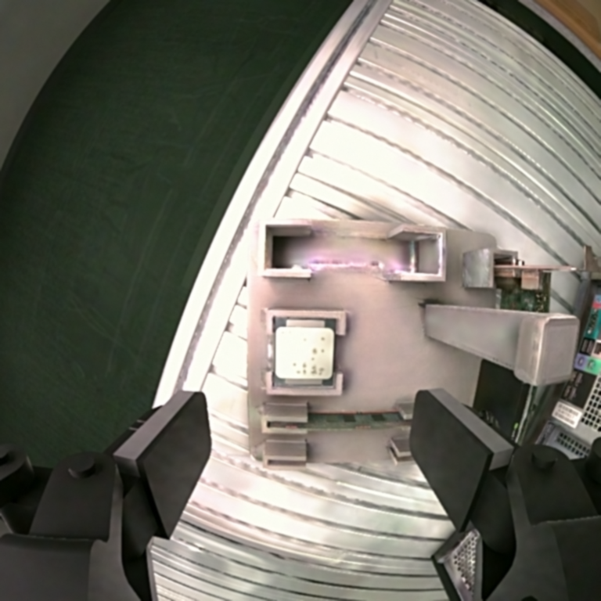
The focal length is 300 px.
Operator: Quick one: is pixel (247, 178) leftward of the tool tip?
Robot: yes
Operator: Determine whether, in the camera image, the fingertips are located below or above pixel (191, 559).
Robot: above
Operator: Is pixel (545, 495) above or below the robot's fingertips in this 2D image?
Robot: below
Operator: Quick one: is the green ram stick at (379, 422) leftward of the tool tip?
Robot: no
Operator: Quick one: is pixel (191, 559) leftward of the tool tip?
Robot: yes
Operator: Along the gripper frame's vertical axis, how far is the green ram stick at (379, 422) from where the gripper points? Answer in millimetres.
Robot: down by 72 millimetres
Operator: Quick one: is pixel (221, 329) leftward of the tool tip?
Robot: yes
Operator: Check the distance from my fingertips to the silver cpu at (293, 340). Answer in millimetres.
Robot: about 137 millimetres
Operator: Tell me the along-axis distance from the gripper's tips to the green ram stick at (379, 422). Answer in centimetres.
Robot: about 12.8 centimetres
